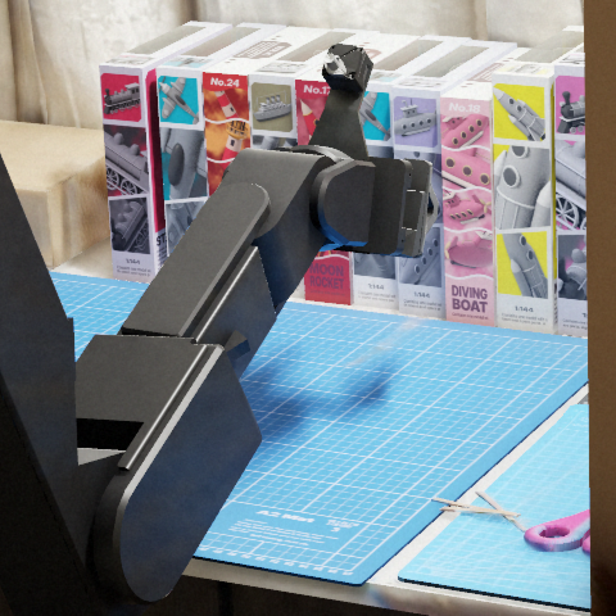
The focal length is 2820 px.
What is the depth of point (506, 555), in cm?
173.2
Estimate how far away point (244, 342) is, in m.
1.745
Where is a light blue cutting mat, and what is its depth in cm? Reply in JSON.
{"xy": [487, 540], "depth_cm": 175.3}
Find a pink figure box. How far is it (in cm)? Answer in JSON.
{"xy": [465, 193], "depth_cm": 210.6}
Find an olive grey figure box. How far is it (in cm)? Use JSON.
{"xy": [277, 119], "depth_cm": 217.5}
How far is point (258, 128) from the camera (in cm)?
218.5
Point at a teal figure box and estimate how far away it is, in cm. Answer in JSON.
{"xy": [189, 159], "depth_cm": 222.1}
